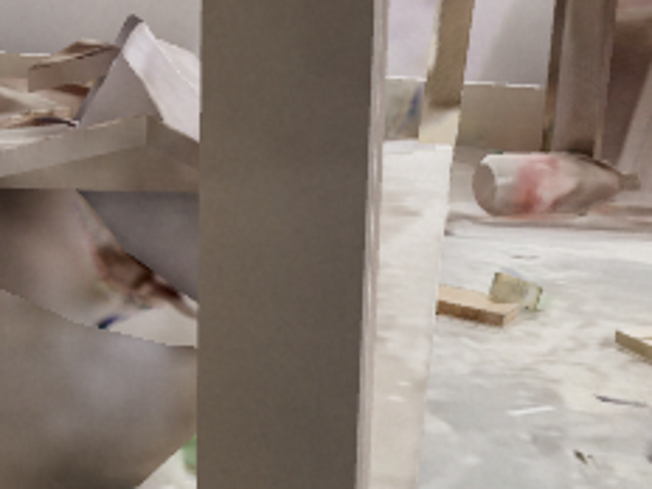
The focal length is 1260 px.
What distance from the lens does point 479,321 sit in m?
1.172

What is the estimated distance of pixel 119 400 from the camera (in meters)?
0.519

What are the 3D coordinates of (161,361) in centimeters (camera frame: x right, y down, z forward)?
(-6.7, 4.8, 51.3)

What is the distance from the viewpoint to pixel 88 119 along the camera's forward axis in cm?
53.9

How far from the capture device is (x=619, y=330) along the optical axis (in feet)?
3.759

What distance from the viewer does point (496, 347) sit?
1.119 m

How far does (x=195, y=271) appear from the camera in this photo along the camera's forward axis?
20.81 inches

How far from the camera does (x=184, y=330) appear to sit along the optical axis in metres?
0.517

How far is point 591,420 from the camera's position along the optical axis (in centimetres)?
98.2

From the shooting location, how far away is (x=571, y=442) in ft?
3.078

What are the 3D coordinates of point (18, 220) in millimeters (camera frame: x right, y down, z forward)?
(-131, -10, 527)

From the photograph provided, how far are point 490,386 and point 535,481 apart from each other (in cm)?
16.5

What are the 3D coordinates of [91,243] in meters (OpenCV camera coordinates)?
(-0.100, 0.000, 0.529)
